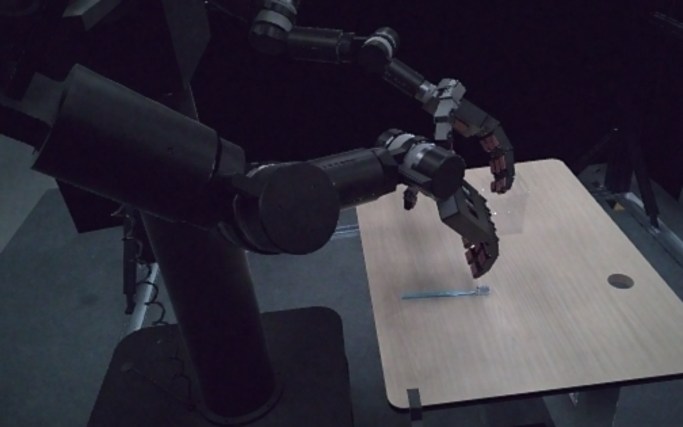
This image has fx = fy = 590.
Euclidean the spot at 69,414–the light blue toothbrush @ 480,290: 4.7 ft
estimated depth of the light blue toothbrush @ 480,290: 4.0 ft
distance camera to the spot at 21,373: 6.8 ft
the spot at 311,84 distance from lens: 8.2 ft
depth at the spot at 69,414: 6.2 ft
